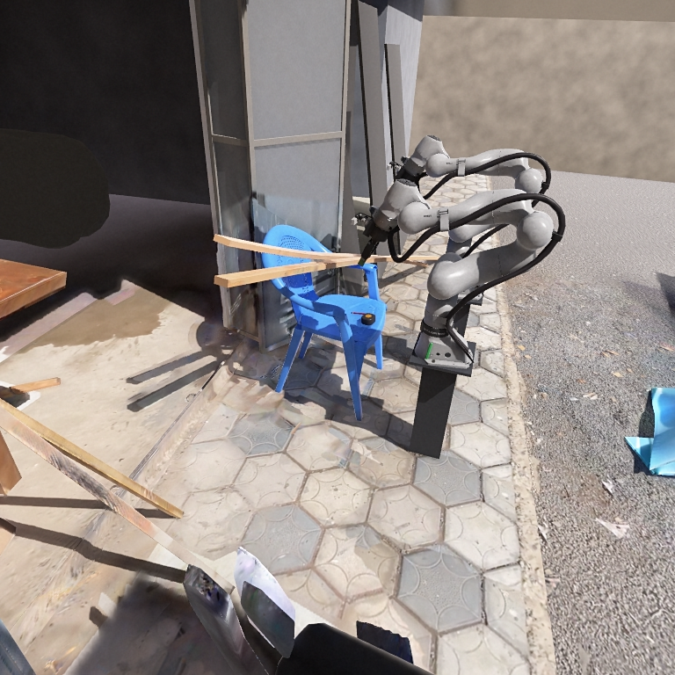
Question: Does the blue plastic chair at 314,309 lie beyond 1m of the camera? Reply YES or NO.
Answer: YES

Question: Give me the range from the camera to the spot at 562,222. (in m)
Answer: 1.44

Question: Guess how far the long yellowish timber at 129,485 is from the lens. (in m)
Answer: 1.47

